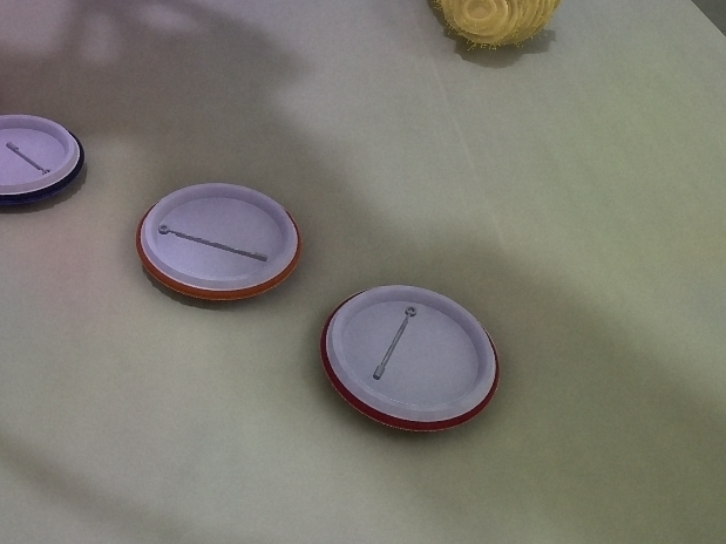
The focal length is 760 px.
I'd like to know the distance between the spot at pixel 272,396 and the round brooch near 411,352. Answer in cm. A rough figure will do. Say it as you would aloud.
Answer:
four centimetres
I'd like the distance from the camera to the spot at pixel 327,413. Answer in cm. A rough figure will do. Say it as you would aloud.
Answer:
twenty centimetres
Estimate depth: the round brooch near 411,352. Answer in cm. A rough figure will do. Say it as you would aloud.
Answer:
twenty-one centimetres
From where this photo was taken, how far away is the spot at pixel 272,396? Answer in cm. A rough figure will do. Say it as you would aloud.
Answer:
twenty centimetres
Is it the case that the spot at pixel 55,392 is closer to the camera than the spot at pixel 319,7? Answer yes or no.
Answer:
yes
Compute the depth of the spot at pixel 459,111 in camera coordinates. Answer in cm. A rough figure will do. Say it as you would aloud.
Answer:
thirty-two centimetres
